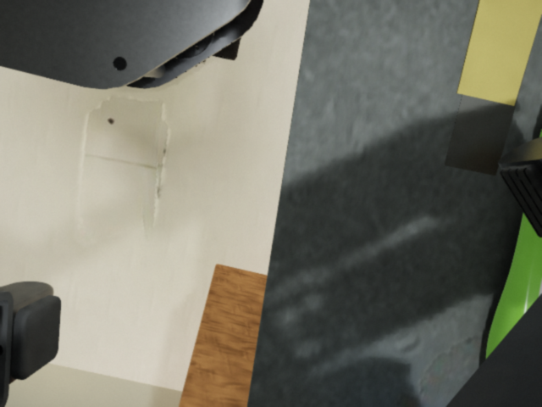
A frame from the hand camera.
which of the surface at <494, 372> and the small scraper at <485, 122> does the camera see from farther away
the small scraper at <485, 122>
Where along the depth axis is the surface at <528, 21>, counting from the camera? Roughly is fine. Don't use digits.
fifteen centimetres
Please give distance of the small scraper at <485, 122> from the surface at <223, 13>. Roughly is fine. Don't use digits.
thirty-seven centimetres
Am I right that the surface at <223, 13> is closer to the camera than the surface at <522, 11>, or not? Return a boolean.
false
What's the range from the camera to the surface at <112, 36>? Roughly is fine. Don't use digits.
forty-seven centimetres
How much distance lies between the surface at <112, 36> and the surface at <57, 58>, point to point? Roughly is fine. Don't use digits.
six centimetres
What distance is the surface at <57, 58> from the camera at? Roughly is fine. Don't use digits.
forty-eight centimetres
At what distance from the camera does the surface at <168, 32> appear? Roughly is fine. Don't use digits.
forty-seven centimetres
